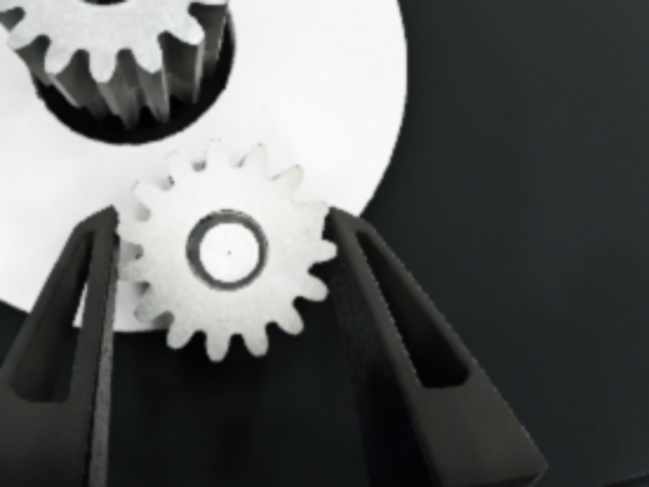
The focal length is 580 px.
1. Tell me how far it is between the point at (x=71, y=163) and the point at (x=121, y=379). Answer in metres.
0.054 m
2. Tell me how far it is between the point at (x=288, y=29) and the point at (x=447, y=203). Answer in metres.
0.061 m
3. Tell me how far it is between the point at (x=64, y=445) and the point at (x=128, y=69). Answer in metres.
0.066 m
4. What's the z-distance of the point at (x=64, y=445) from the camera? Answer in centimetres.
5.9 cm
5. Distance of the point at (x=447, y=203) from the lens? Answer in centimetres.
15.3 cm
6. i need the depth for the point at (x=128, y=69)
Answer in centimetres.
9.5 cm
